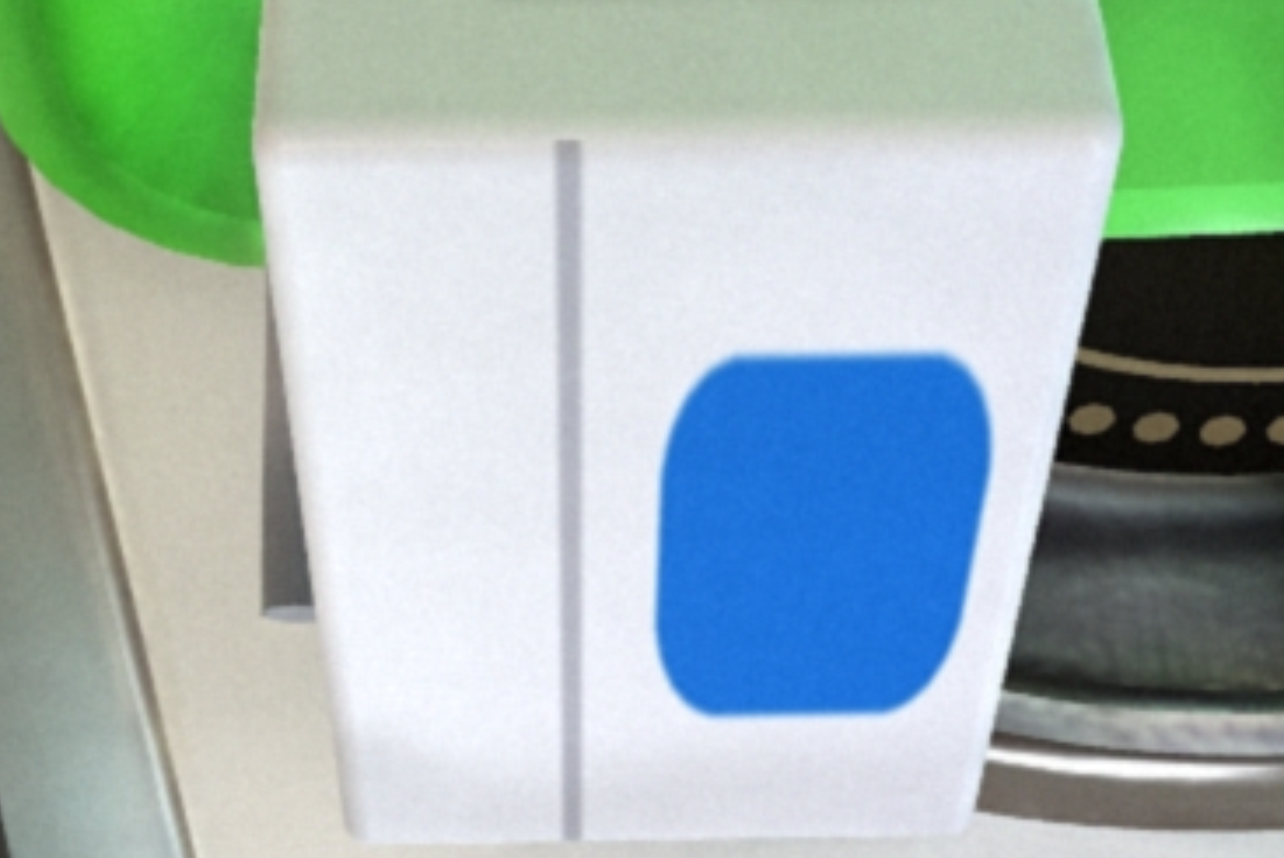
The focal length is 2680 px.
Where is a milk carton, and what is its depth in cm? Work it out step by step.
Position in the image: (799, 306)
Endpoints: (265, 287), (1090, 287)
Span in the image = 1090 − 265 = 825 px
True span ≈ 4.0 cm
Depth = focal length × true span ÷ span in the image = 2680 × 4.0 ÷ 825 = 13.0 cm
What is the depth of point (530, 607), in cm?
14.9
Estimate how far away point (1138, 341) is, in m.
0.352
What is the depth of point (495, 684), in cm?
15.5
